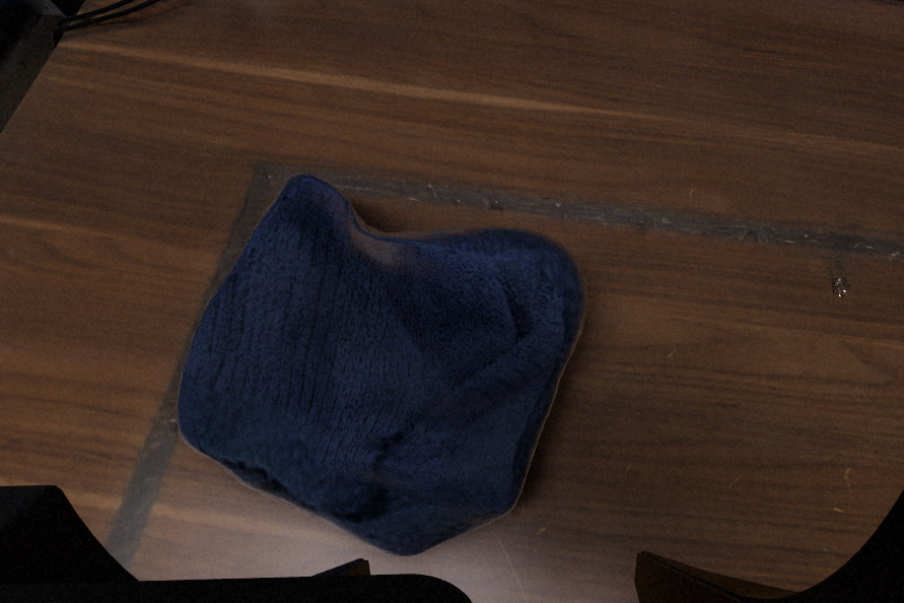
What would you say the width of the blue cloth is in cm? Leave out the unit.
21.8
